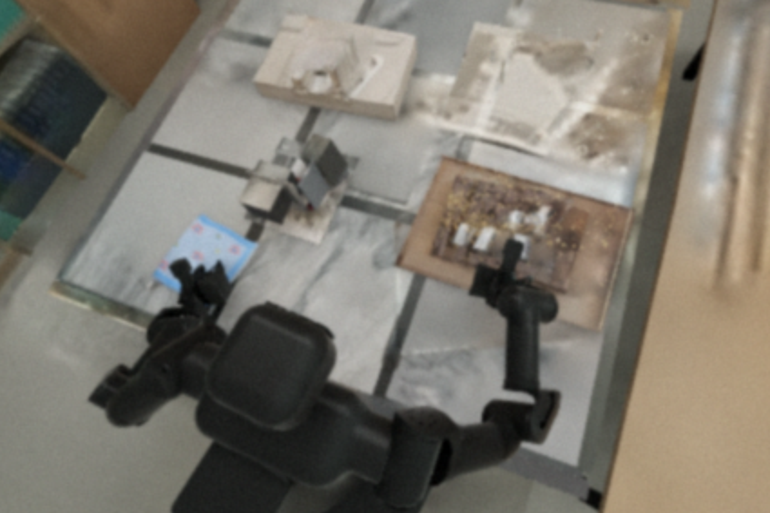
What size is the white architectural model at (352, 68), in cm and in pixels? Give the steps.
True size ≈ 56.1 cm
Edges: (266, 52), (409, 79)
Apparent size = √((409 − 266)² + (79 − 52)²) = 146 px
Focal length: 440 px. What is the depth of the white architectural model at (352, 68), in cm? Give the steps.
Depth = focal length × true size ÷ apparent size = 440 × 56.1 ÷ 146 = 169.1 cm
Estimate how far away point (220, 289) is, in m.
1.318
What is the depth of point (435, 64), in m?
1.685
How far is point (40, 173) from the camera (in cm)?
206.8
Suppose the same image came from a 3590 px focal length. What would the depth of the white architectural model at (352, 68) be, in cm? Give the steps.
Depth = focal length × true size ÷ apparent size = 3590 × 56.1 ÷ 146 = 1379.4 cm
